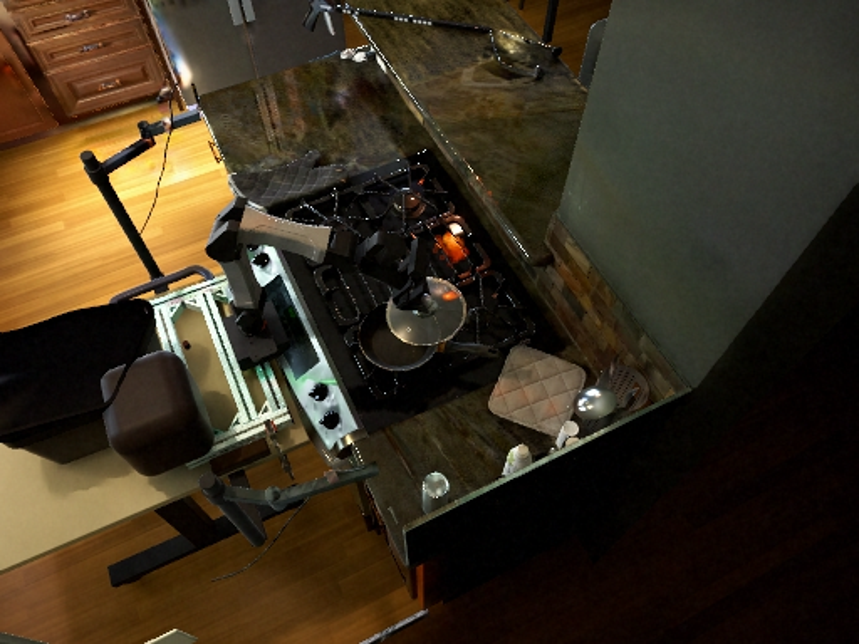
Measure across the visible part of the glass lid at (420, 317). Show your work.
Physical size ≈ 18.7 cm
Opposite edges: (393, 333), (461, 295)
Size in the image = √((461 − 393)² + (333 − 295)²) = 78 px
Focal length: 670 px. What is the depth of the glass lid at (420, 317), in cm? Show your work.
Distance = focal length × physical size / size in the image = 670 × 18.7 / 78 = 160.6 cm
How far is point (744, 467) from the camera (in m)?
2.523
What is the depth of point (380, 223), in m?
1.904
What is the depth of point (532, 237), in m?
1.707
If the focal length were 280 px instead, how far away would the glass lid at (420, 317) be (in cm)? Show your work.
Distance = focal length × physical size / size in the image = 280 × 18.7 / 78 = 67.1 cm
